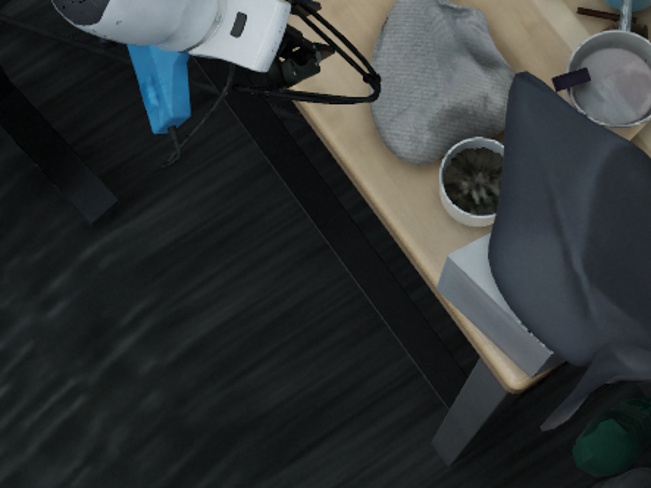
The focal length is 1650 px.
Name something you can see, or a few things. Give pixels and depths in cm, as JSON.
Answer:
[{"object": "light grey carton", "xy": [482, 303], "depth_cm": 156.3}]

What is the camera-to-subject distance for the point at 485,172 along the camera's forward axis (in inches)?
65.40

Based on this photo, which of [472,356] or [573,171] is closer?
[573,171]

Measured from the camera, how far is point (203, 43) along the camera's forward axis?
138.9cm

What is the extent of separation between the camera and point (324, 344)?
2.689 metres

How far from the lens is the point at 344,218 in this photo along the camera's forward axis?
2.371m

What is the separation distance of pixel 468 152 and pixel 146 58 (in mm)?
369

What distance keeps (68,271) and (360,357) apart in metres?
0.499

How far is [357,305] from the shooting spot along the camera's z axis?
2.704 metres

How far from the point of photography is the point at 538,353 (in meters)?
1.542

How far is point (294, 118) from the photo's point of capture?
2.723 meters

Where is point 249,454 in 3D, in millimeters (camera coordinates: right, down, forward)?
(-122, 337, 2651)

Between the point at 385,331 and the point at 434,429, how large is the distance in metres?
0.177

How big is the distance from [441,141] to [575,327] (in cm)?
28.5

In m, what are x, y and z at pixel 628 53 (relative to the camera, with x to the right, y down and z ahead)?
(0.298, -0.187, 1.625)

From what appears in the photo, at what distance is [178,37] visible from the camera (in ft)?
4.480

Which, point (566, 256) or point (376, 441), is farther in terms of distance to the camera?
point (376, 441)

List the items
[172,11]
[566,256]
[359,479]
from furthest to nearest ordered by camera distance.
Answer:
[359,479] → [566,256] → [172,11]
